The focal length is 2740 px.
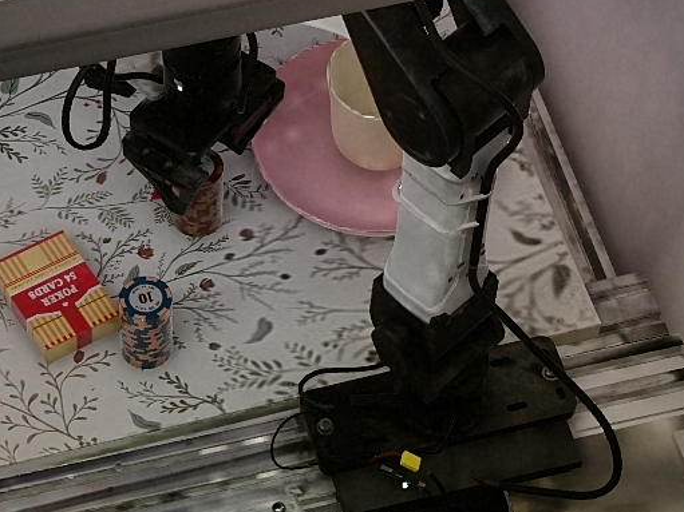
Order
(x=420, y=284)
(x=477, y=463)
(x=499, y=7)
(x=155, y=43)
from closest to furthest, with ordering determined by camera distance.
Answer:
(x=155, y=43)
(x=499, y=7)
(x=420, y=284)
(x=477, y=463)

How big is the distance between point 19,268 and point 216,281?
15.3cm

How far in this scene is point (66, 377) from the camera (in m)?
2.080

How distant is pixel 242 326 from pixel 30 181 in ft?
0.713

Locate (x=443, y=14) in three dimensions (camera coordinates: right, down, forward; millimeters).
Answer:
(85, -203, 2303)

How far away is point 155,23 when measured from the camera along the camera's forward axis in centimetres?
115.6

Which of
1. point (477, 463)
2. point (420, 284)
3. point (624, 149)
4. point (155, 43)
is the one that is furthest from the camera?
point (624, 149)

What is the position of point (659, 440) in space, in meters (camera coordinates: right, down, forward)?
(0.239, 0.139, 2.064)

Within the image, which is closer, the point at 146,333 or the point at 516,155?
the point at 146,333

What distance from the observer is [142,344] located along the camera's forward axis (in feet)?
6.753

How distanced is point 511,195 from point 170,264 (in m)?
0.281

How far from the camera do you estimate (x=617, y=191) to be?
2.211 meters

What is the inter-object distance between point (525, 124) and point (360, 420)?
38.1 centimetres

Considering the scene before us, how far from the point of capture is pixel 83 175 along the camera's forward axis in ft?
7.178

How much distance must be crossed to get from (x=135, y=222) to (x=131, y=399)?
0.536 ft

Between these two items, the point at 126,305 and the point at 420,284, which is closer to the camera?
the point at 420,284

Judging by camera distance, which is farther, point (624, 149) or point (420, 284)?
point (624, 149)

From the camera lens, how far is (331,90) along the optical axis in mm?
2135

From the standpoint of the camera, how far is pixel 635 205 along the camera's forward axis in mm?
2171

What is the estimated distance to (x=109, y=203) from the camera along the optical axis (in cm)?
217.4

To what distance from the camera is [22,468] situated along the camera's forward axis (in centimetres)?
204.7

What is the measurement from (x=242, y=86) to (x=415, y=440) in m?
0.304

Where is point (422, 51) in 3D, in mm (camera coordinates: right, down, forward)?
(50, -128, 1711)
